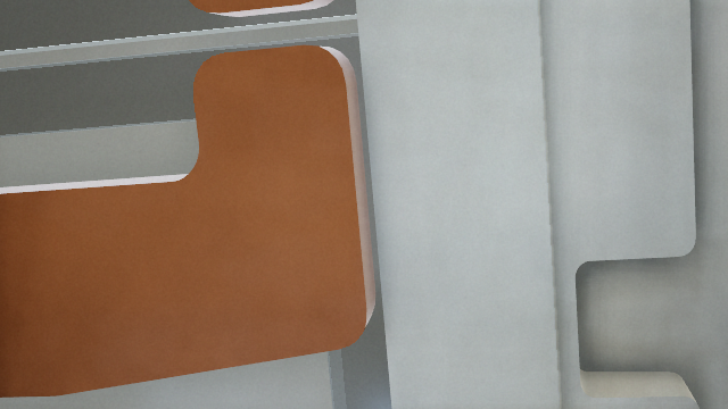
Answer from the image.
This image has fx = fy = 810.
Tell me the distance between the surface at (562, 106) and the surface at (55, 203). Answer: 0.060 meters.
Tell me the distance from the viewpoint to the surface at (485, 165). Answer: 0.092 meters.
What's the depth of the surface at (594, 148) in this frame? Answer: 0.093 meters.
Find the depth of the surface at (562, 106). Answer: 0.093 meters.
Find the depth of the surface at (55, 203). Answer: 0.095 meters.
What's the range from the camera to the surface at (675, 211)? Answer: 0.093 meters.
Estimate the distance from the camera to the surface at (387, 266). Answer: 0.096 meters.
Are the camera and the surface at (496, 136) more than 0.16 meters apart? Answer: No.
